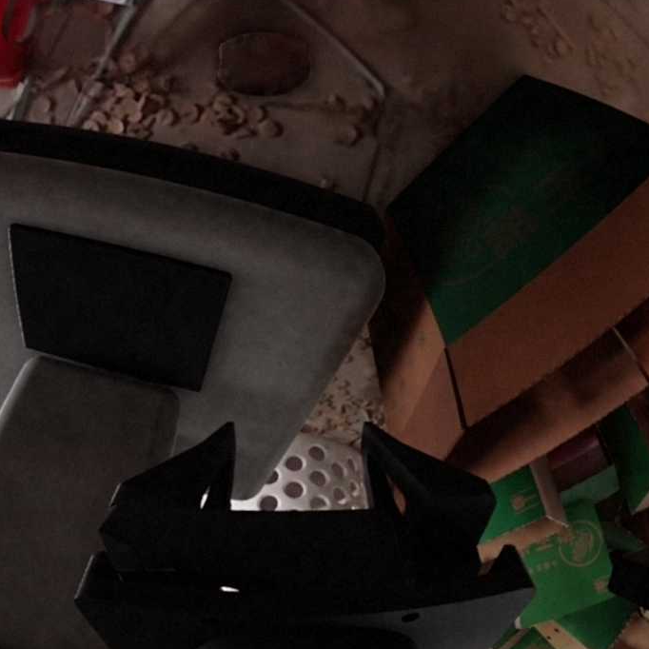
**Question:** i need the depth for point 368,309
Use millimetres.
**Answer:** 353

**Question:** Looking at this photo, what's the depth of point 410,263, in millimetres?
**Answer:** 403

**Question:** Is point 620,157 less than 100 mm out from the lens? Yes or no?
**Answer:** no

**Question:** the depth at point 39,471, in millimetres?
**Answer:** 243

**Question:** What's the distance between point 368,309 and point 643,552, in millimetres?
**Answer:** 285

**Question:** So how far away from us is point 481,308 in this picture, in millimetres?
**Answer:** 295

**Question:** What's the depth of point 643,552 in this frame, in millimetres?
**Answer:** 159

